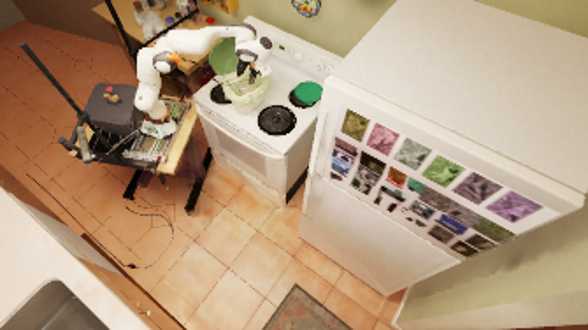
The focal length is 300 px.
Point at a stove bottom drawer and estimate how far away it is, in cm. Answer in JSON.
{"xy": [279, 202], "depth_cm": 239.6}
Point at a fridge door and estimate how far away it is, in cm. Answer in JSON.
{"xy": [358, 243], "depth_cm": 170.9}
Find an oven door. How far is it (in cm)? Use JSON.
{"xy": [274, 171], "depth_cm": 201.4}
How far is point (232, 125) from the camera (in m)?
1.914
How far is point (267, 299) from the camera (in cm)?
216.3
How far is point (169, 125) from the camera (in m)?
1.929
